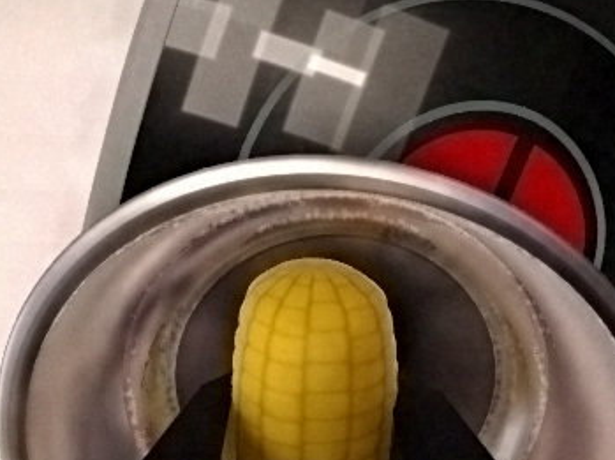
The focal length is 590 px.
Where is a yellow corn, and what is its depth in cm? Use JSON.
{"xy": [321, 370], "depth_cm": 8.7}
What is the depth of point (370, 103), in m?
0.111
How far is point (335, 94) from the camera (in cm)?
11.0
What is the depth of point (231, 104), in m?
0.111
